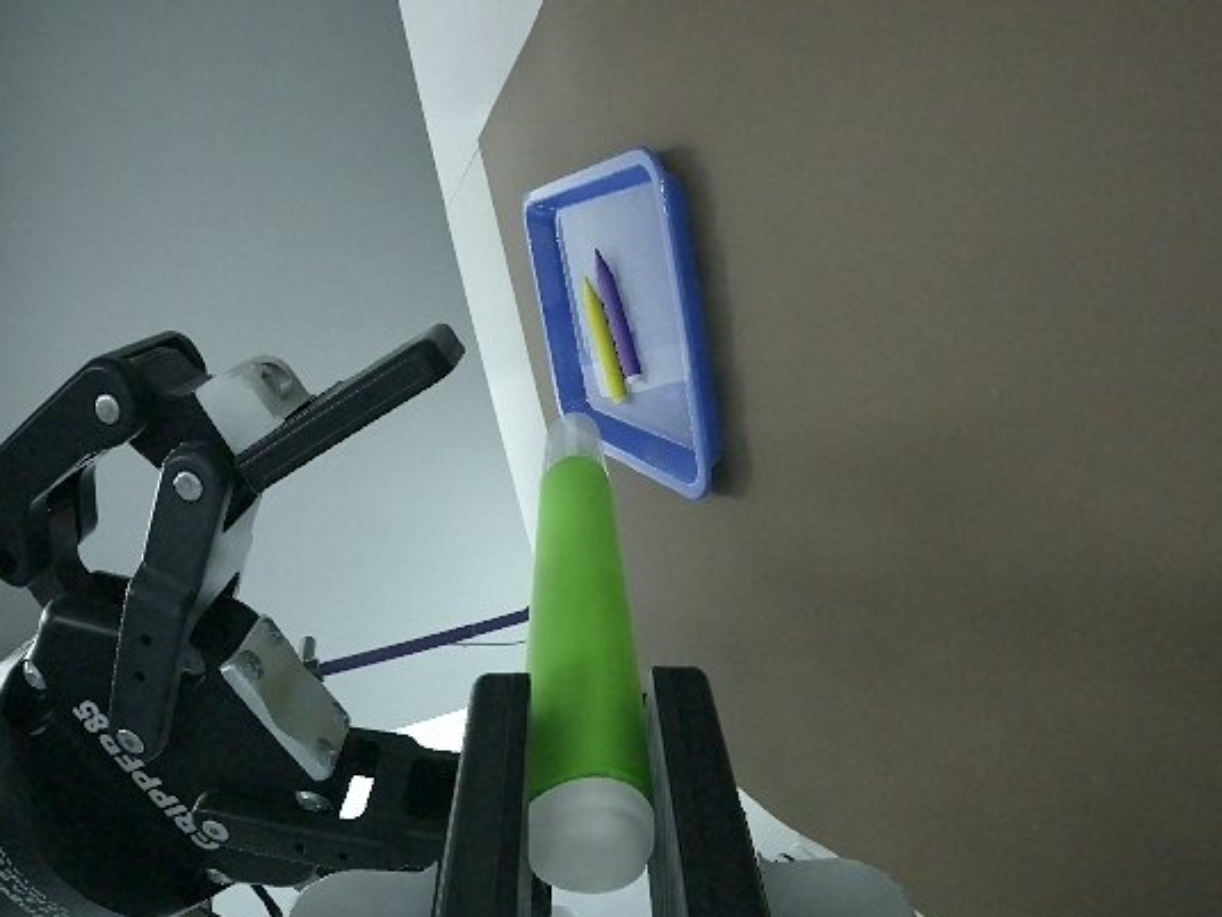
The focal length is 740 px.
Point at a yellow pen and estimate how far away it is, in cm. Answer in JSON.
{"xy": [616, 382], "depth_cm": 68.6}
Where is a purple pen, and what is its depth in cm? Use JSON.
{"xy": [607, 283], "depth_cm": 64.6}
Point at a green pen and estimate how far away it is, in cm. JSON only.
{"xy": [593, 726], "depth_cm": 7.4}
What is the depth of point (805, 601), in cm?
48.5
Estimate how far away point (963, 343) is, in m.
0.30
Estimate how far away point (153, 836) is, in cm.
12.8
